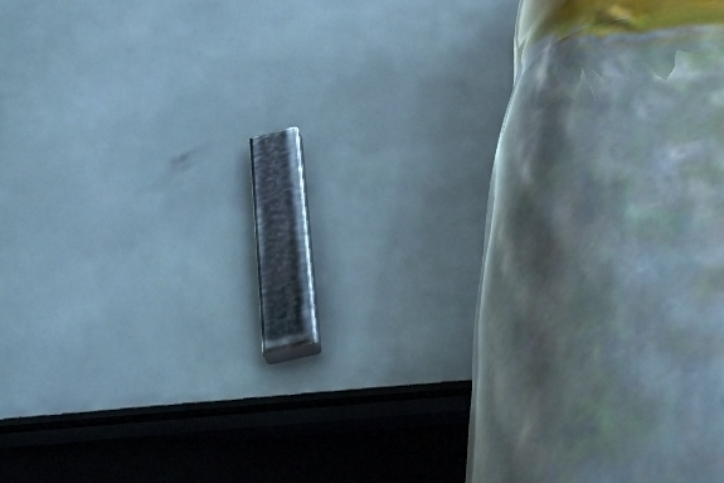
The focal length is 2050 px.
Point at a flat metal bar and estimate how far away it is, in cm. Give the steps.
Location: (283, 172)
Endpoints: (255, 247), (312, 243)
Apparent span = √((312 - 255)² + (247 - 243)²) = 57 px
True span ≈ 1.1 cm
Distance = focal length × true span / apparent span = 2050 × 1.1 / 57 = 39.6 cm
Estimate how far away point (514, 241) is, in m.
0.304
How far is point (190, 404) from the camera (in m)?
0.372
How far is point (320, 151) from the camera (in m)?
0.409
